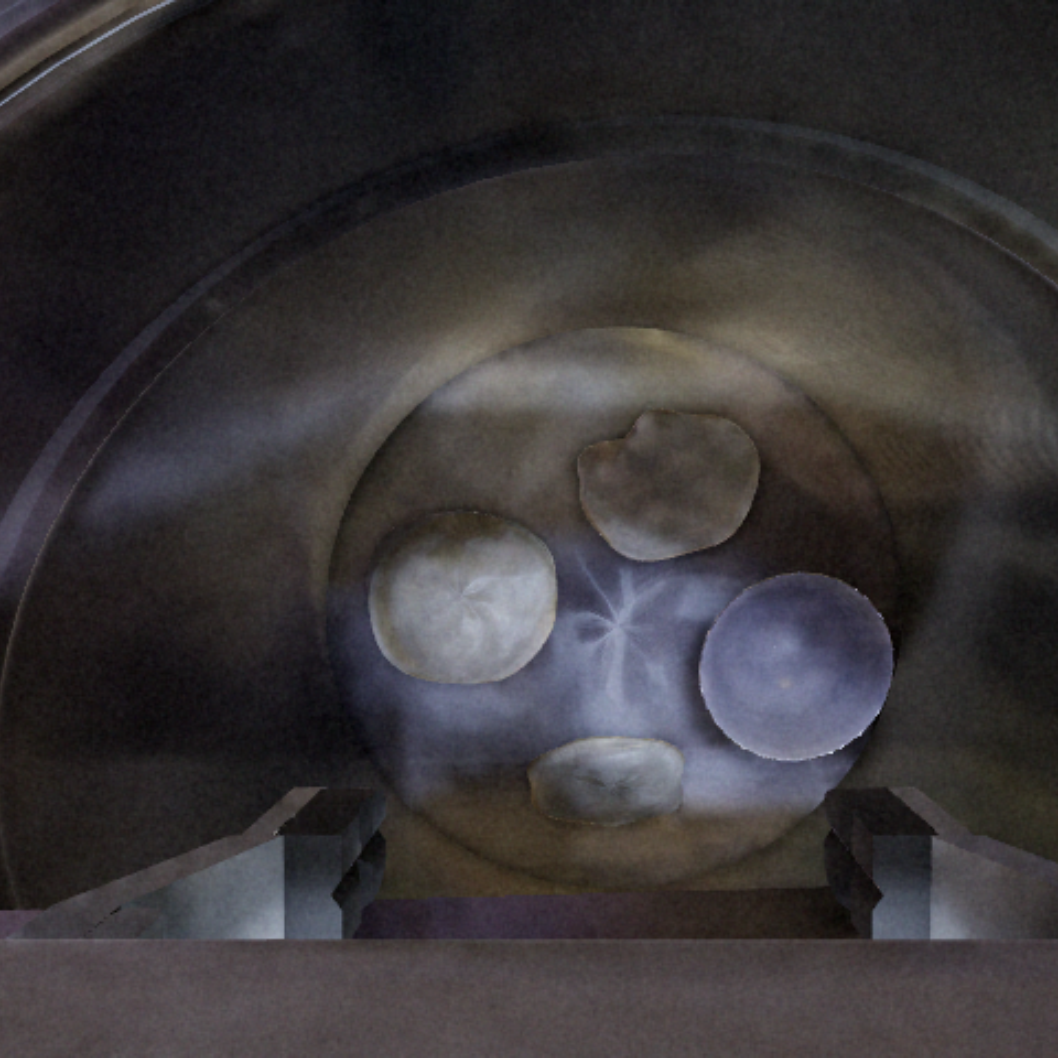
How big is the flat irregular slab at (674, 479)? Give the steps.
Real size ≈ 13.9 cm
Opposite edges: (582, 503), (757, 459)
Size in the image = √((757 − 582)² + (503 − 459)²) = 180 px
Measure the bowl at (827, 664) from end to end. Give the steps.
Real size ≈ 14.5 cm
Opposite edges: (698, 666), (894, 666)
Size in the image = 894 − 698 = 196 px
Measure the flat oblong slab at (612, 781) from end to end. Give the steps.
Real size ≈ 12.4 cm
Opposite edges: (529, 781), (680, 781)
Size in the image = 680 − 529 = 151 px
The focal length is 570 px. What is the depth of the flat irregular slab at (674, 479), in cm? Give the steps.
Distance from the camera = focal length × real size ÷ size in the image = 570 × 13.9 ÷ 180 = 44.0 cm
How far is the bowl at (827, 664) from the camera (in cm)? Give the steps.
Distance from the camera = focal length × real size ÷ size in the image = 570 × 14.5 ÷ 196 = 42.2 cm
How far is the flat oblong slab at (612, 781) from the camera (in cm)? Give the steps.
Distance from the camera = focal length × real size ÷ size in the image = 570 × 12.4 ÷ 151 = 46.8 cm
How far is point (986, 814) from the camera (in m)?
0.349
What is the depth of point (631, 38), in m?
0.131
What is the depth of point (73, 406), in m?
0.167
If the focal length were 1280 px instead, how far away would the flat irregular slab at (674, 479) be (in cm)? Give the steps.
Distance from the camera = focal length × real size ÷ size in the image = 1280 × 13.9 ÷ 180 = 98.8 cm
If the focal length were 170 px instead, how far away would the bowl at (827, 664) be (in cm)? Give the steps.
Distance from the camera = focal length × real size ÷ size in the image = 170 × 14.5 ÷ 196 = 12.6 cm
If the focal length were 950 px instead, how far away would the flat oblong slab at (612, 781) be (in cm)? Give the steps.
Distance from the camera = focal length × real size ÷ size in the image = 950 × 12.4 ÷ 151 = 78.0 cm
